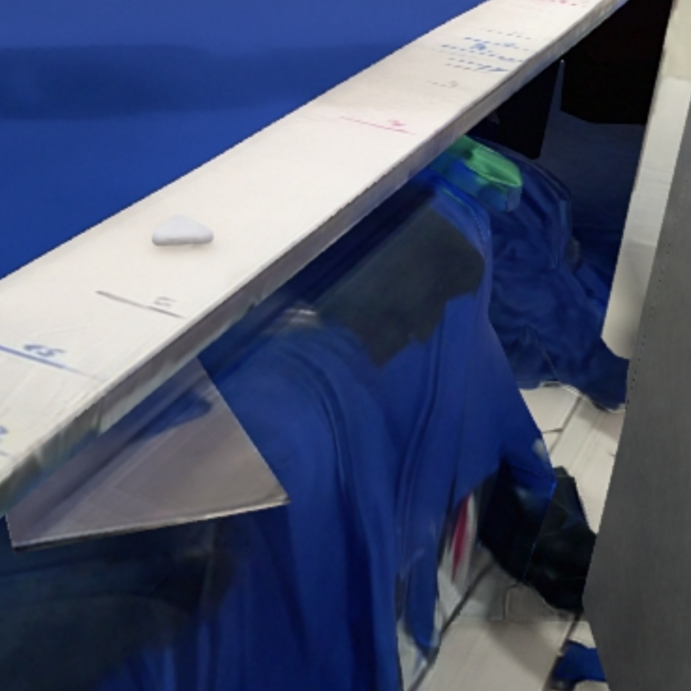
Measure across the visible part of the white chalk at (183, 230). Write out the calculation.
True span ≈ 2.4 cm
Edge pixels: (155, 230), (210, 230)
Span in the image = 210 - 155 = 55 px
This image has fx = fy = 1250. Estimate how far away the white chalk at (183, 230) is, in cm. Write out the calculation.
Depth = focal length × true span / span in the image = 1250 × 2.4 / 55 = 54.5 cm
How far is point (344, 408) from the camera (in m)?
1.096
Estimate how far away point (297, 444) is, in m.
1.014
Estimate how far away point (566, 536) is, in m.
1.748
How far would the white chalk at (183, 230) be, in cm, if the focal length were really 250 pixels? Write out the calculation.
Depth = focal length × true span / span in the image = 250 × 2.4 / 55 = 10.9 cm
